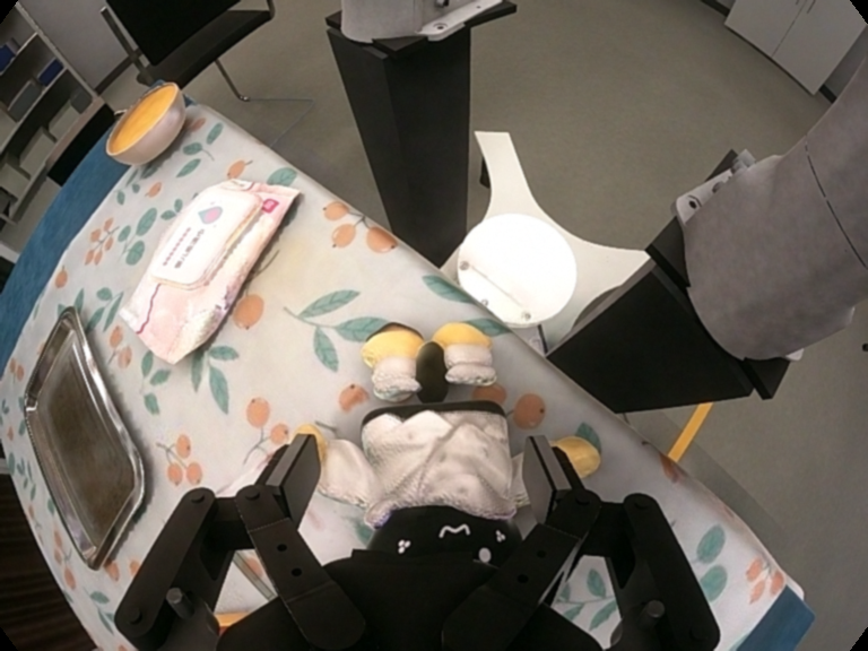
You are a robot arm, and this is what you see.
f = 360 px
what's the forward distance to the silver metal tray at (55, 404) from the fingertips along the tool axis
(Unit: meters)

Close to 0.089m.

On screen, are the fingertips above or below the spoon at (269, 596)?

In the 2D image, the fingertips are above the spoon at (269, 596).

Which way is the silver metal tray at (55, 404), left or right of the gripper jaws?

Confirmed: left.

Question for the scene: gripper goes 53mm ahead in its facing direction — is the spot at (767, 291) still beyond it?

no

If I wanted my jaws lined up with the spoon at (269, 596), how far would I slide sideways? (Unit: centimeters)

11.5cm left to line up with the spoon at (269, 596).

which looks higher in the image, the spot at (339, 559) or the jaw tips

In the image, the jaw tips appear higher than the spot at (339, 559).

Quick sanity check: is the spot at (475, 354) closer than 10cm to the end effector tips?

yes

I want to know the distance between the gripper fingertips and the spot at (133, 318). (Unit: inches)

Approximately 10.5in.

